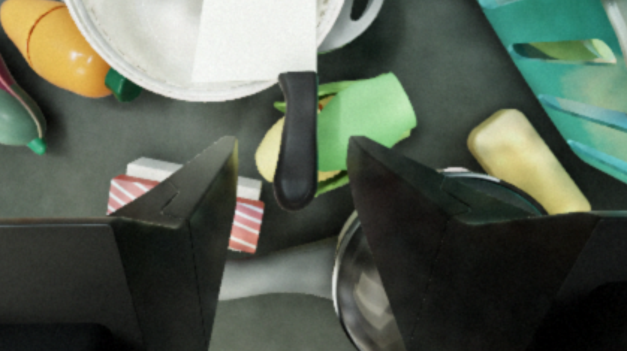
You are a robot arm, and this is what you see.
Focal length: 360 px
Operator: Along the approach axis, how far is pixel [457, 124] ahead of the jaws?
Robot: Approximately 8.9 cm.
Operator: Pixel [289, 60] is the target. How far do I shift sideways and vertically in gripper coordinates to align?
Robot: Right: 0.2 cm and up: 1.7 cm.
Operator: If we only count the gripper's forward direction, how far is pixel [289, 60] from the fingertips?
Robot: Approximately 4.5 cm.
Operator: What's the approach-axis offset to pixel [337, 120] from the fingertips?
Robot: Approximately 5.2 cm.
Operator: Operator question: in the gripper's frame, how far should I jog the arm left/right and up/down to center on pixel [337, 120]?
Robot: Right: 2.5 cm and down: 1.2 cm.
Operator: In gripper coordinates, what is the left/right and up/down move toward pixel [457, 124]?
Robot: Right: 10.1 cm and down: 3.2 cm.
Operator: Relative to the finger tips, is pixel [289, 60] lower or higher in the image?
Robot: Higher.
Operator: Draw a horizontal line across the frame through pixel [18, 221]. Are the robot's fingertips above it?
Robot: Yes.
